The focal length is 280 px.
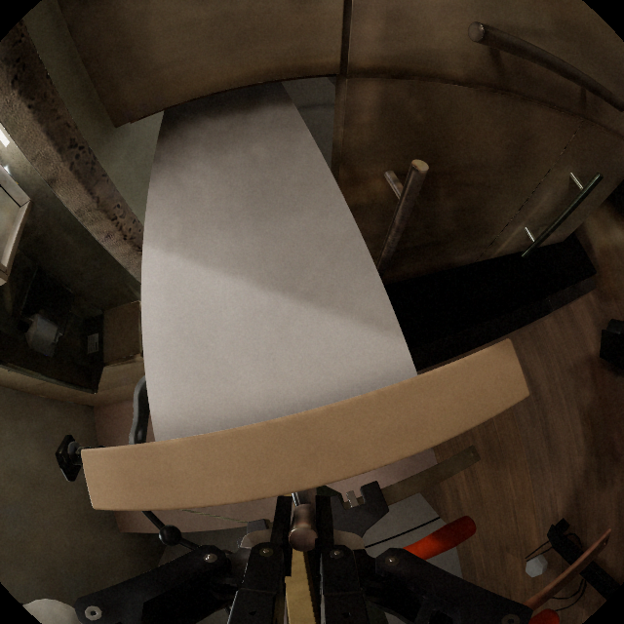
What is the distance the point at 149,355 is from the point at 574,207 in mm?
466

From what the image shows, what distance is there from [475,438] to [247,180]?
1.534m

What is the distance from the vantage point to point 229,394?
0.082 metres

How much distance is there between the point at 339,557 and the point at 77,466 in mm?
650

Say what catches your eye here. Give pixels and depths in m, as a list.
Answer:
- flat panel [262, 347]: 0.088 m

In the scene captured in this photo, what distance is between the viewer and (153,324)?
90 millimetres

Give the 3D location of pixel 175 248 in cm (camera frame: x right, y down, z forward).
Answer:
(-5.4, -2.5, 10.2)

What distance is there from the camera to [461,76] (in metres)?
0.122

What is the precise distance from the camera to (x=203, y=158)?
0.123 meters

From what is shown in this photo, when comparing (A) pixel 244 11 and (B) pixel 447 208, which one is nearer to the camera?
(A) pixel 244 11

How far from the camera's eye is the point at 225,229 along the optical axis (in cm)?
10.5

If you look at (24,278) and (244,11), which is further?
(24,278)

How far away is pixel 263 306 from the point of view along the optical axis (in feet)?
0.304

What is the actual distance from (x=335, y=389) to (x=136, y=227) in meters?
0.146

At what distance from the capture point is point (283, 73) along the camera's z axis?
0.365 feet

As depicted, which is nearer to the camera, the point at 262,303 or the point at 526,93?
the point at 262,303

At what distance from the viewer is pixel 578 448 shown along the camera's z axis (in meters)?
0.540

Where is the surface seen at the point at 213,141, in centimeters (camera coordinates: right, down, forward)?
(-5.3, -9.2, 12.8)
